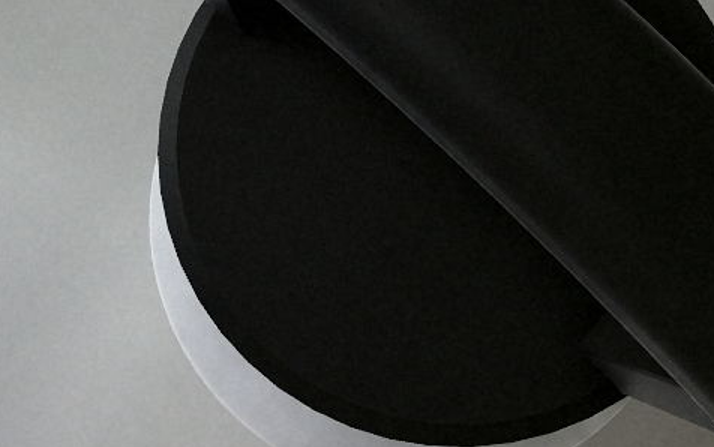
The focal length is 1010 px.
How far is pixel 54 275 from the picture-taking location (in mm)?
355

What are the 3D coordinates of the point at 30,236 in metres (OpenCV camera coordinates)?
(-0.116, 0.004, 0.357)

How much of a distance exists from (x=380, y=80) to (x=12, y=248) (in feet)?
0.991

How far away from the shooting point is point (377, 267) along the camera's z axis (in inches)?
4.47

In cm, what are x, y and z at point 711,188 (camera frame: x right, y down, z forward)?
(2.7, -0.3, 7.6)

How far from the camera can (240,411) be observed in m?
0.155

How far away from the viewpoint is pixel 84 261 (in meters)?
0.356

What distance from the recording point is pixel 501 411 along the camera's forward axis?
0.111 m

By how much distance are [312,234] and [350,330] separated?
0.45 inches

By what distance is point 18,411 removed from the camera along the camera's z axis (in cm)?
34.8

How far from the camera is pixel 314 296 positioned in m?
0.113

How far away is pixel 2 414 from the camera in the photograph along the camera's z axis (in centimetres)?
34.7

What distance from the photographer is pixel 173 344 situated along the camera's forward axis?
1.154 feet

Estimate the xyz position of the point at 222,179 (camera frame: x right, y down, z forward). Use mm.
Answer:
(-15, -5, 115)

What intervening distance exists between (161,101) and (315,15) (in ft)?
0.960
